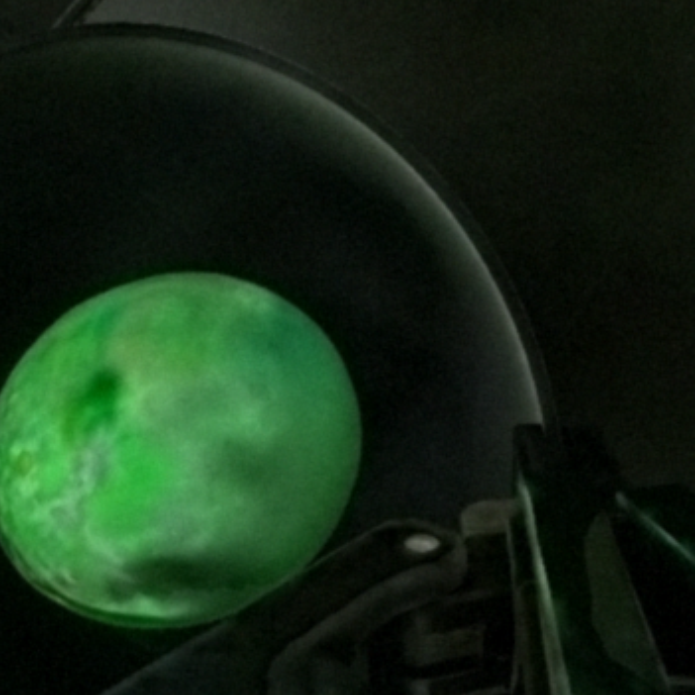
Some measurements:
the spot at (x=50, y=373)/the spot at (x=286, y=658) farther from lens - the spot at (x=50, y=373)
larger camera distance the green ball near (x=119, y=474) or the spot at (x=208, y=109) - the spot at (x=208, y=109)
depth at the spot at (x=183, y=638) - 9 in
range to the spot at (x=458, y=212) - 6 in
line length the green ball near (x=119, y=474) to the spot at (x=458, y=212) - 3 in
spatial distance the spot at (x=50, y=373) to the spot at (x=208, y=109) - 3 in
